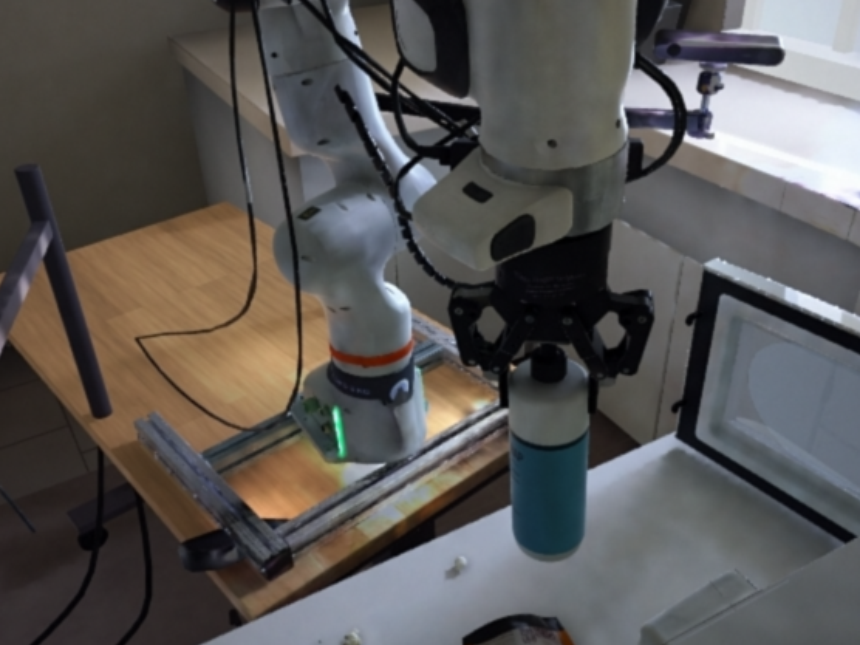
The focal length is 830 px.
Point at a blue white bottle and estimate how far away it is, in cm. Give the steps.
Position in the image: (554, 449)
Endpoints: (510, 460), (587, 460)
Size in pixels = 587 - 510 = 77 px
Real size ≈ 6.0 cm
Distance = focal length × real size / size in pixels = 830 × 6.0 / 77 = 64.7 cm
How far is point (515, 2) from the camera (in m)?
0.408
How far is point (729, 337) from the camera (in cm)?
109.1
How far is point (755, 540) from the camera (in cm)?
108.7
